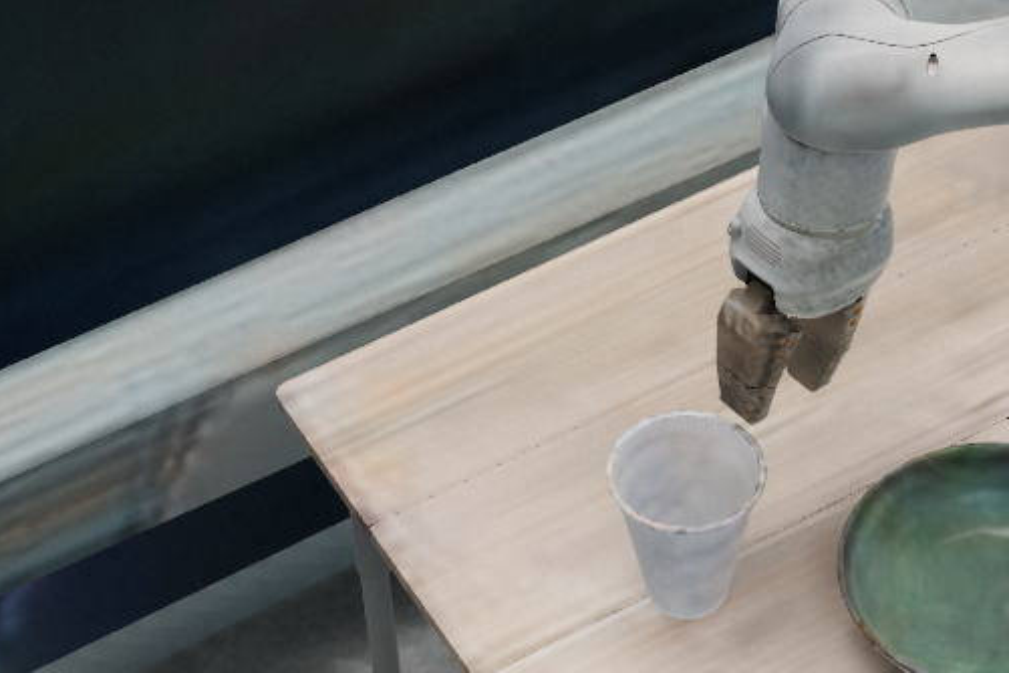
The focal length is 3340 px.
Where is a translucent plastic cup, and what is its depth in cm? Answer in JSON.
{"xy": [695, 492], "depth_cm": 220.1}
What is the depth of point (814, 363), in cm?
213.1
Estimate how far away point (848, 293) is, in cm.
203.4
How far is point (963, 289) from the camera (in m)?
2.384
